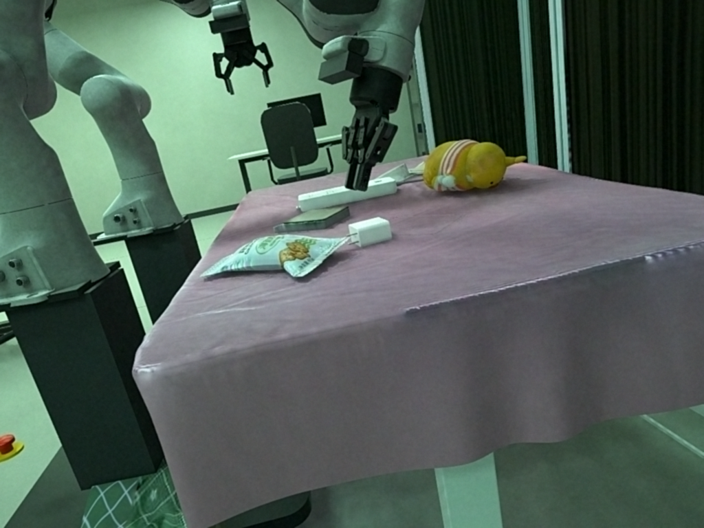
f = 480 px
What depth would a depth sensor at the camera report for the yellow plush toy at column 463, row 164? Answer: Approximately 925 mm.
what is distance of pixel column 634, row 212 to the camera Answer: Approximately 619 mm.
Would you say pixel column 120, row 78 lies more than 3000 mm from where the camera is? Return a boolean. Answer: False
how much farther is pixel column 115, row 132 compared to the white snack bag at column 310, row 252 Answer: Approximately 515 mm.
what depth is the white power strip at column 320, row 202 at Answer: Approximately 1106 mm.
How far is the white power adapter at column 367, row 237 from me, looking through this camera? Answer: Approximately 710 mm.
Let me know the depth of pixel column 581, row 349. Answer: Approximately 484 mm.
Report the point-to-point distance between the white snack bag at column 310, row 252 and pixel column 120, row 78. Answer: Approximately 843 mm.
